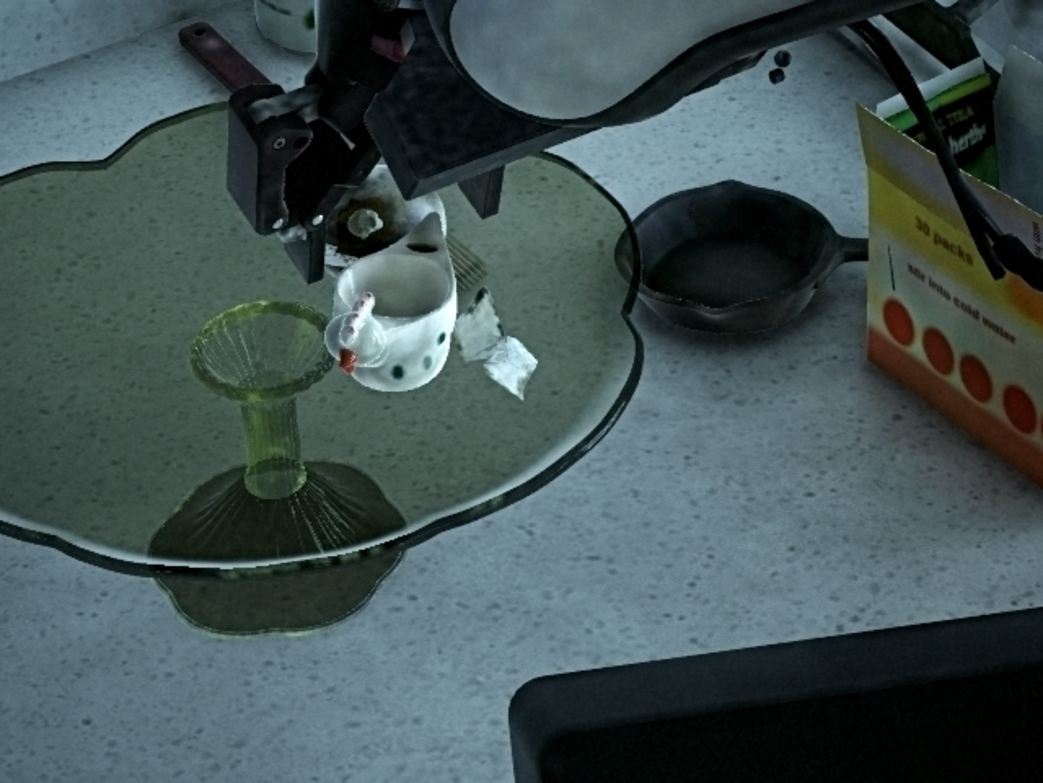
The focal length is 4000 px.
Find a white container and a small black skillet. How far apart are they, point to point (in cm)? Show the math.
White container: pixel (411, 291), depth ≈ 156.6 cm
Small black skillet: pixel (752, 266), depth ≈ 178.3 cm
Offset in the image plane ≈ 15.2 cm
Depth offset = 178.3 - 156.6 = 21.7 cm
Straight-line distance = √(offset in the image plane² + depth offset²) = √(15.2² + 21.7²) = 26.5 cm
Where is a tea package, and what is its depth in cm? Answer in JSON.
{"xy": [960, 101], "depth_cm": 167.4}
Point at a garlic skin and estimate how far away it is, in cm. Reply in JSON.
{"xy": [484, 335], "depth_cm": 157.0}
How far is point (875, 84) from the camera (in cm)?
189.8
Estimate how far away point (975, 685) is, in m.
0.796
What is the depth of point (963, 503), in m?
1.652
